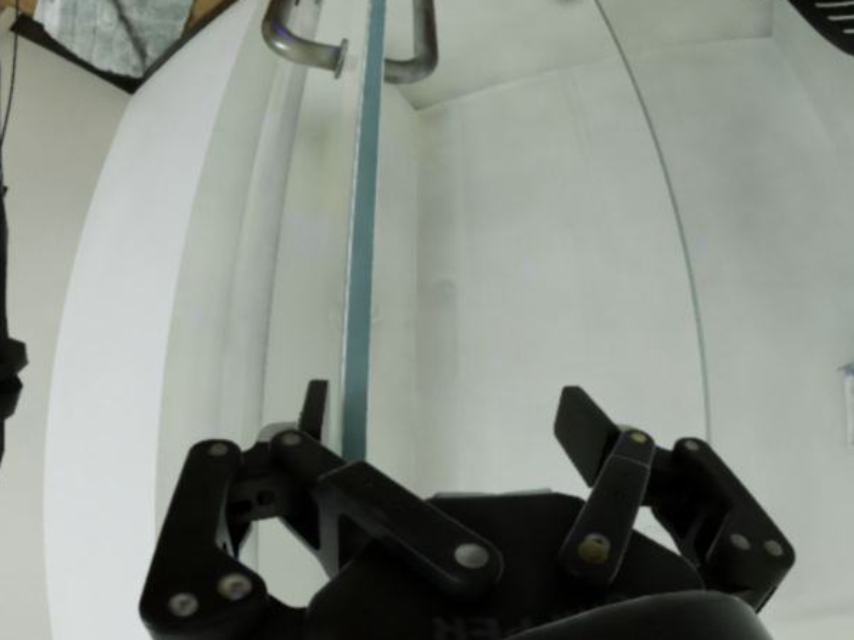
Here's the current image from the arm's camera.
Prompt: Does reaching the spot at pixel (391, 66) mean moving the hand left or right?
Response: Left

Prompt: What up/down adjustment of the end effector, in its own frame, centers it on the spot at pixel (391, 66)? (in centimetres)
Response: 16.4cm up

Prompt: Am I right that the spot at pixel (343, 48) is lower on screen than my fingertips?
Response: No

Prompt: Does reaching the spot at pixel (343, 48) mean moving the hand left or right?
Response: Left

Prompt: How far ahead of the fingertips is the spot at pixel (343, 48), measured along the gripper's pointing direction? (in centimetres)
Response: 14.9cm

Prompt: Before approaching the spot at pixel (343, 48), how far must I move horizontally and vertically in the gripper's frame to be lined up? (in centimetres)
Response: 4.3cm left, 17.4cm up

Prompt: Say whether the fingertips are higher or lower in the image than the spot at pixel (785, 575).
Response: Higher

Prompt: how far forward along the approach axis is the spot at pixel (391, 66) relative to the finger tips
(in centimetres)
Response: 16.3cm

